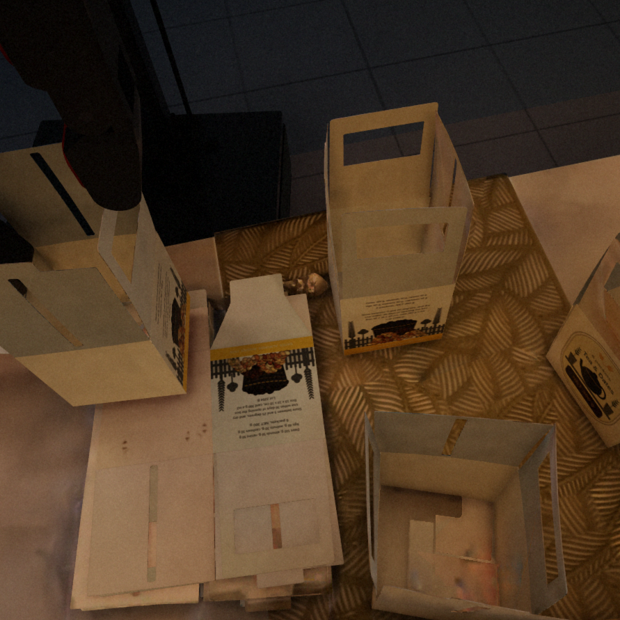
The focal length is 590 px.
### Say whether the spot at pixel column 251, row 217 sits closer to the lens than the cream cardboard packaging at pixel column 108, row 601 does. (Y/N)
N

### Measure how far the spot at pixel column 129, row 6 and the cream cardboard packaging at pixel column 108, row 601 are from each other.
32.1 inches

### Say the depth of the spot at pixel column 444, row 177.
19.6 inches

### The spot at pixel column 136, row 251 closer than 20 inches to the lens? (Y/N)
Y

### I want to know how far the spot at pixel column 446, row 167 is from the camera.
19.2 inches

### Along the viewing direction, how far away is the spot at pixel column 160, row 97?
40.9 inches

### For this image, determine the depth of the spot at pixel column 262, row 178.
45.2 inches

